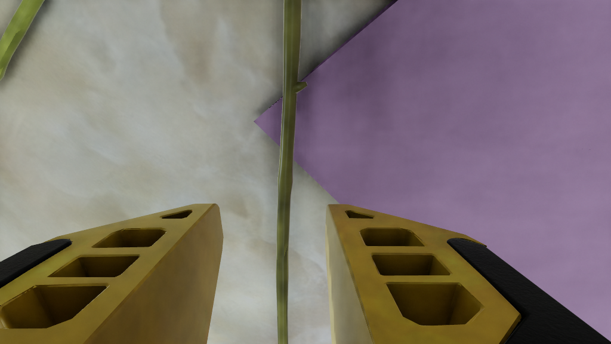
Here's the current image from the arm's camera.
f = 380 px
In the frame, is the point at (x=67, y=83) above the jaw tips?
yes
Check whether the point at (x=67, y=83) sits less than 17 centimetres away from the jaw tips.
yes
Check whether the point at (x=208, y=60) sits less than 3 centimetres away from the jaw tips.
no
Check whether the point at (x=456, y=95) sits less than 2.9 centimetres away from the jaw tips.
no
